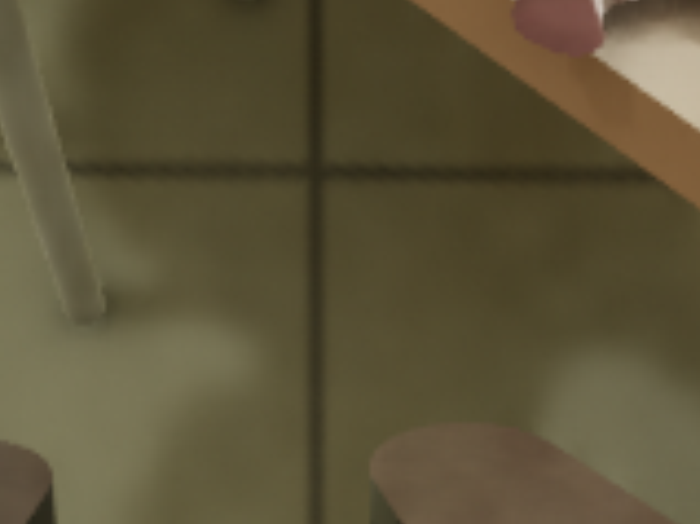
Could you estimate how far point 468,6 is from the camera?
30.3 centimetres

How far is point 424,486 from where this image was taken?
17.6cm

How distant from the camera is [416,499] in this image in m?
0.173

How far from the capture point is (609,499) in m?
0.173

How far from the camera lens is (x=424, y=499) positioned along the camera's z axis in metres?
0.173

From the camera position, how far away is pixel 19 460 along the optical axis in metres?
0.181

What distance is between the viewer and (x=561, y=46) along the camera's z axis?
10.90 inches

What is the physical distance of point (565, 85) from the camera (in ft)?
0.994
